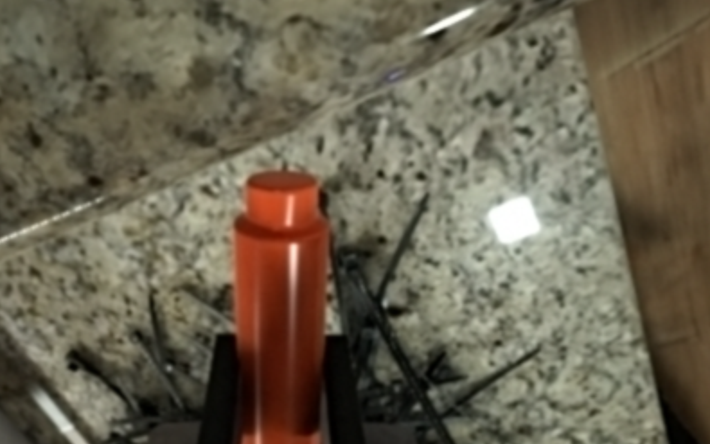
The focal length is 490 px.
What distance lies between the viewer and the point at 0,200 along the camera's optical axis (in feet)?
0.456

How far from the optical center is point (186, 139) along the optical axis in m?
0.137

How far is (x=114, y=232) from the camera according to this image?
0.886 ft

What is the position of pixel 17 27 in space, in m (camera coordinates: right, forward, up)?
(-0.091, 0.121, 0.052)

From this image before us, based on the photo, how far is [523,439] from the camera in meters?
0.352

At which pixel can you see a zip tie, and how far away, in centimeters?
[355,272], 27.5 centimeters

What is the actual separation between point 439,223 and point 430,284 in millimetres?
39

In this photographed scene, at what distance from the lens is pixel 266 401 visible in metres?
0.115

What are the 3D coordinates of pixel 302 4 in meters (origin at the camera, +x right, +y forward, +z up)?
(-0.014, 0.125, 0.055)

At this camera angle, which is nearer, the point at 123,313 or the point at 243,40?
the point at 243,40

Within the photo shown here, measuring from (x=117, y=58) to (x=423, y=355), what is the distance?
9.98 inches

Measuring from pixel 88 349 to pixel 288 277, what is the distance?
0.265 m

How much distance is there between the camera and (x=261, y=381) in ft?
0.373

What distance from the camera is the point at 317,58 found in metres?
0.131

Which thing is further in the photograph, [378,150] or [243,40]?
[378,150]

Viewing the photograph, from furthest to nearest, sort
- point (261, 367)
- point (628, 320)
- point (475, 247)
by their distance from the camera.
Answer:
point (628, 320) > point (475, 247) > point (261, 367)

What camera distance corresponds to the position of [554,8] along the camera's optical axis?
0.138m
